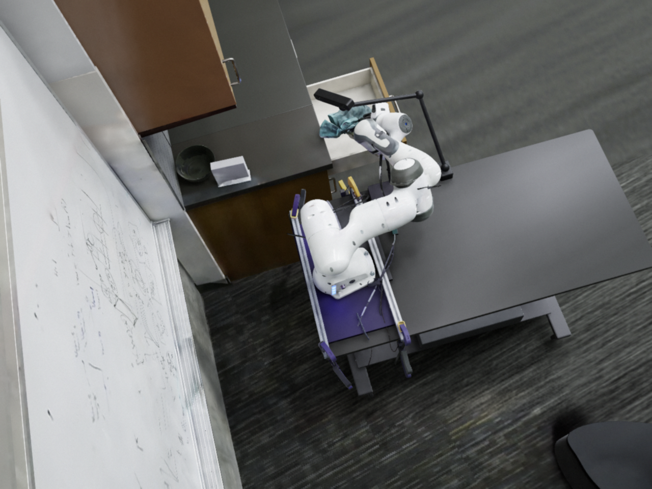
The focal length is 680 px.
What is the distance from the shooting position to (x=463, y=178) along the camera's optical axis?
8.475 feet

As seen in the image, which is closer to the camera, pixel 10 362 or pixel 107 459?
pixel 10 362

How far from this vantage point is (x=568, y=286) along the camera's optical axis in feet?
7.805

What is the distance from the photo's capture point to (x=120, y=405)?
171.6 cm

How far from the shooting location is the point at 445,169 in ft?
8.354

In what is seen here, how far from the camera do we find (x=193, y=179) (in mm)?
2692

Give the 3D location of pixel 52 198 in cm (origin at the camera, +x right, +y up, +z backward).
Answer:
(-67.0, 11.3, -166.6)

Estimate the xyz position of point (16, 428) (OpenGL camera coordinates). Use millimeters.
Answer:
(-536, -319, -1179)

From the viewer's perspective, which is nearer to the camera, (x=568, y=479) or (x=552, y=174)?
(x=552, y=174)

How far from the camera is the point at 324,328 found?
234.9 centimetres

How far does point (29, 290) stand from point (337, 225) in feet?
3.265

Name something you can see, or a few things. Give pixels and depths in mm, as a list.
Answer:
- napkin box (230, 175): 2704 mm
- dark green bowl (200, 162): 2789 mm

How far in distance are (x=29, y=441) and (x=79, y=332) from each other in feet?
1.395

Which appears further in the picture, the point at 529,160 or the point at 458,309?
the point at 529,160

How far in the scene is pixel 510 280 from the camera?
7.887 ft

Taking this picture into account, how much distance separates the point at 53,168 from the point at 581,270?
175.1 centimetres

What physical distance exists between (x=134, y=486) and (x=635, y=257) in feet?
5.944

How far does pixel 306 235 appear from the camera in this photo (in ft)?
6.976
